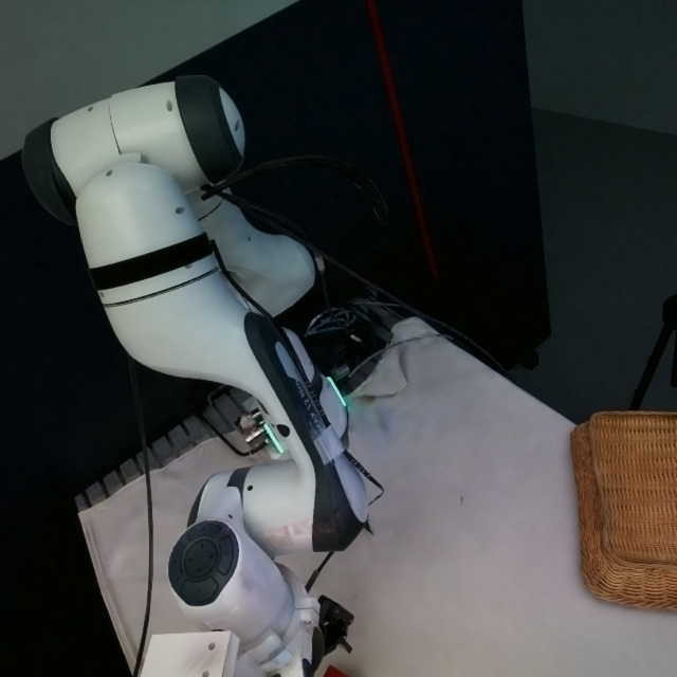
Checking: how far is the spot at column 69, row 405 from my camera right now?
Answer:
Approximately 1146 millimeters.
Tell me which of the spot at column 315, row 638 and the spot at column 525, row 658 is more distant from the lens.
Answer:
Probably the spot at column 525, row 658.
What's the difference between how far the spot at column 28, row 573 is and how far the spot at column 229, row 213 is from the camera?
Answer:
Roughly 530 millimeters.
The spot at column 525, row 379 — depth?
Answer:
It's roughly 2010 millimeters from the lens.
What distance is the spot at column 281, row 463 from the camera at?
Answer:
Depth: 600 millimeters.
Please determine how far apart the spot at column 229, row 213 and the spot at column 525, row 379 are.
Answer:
It comes to 1533 millimeters.
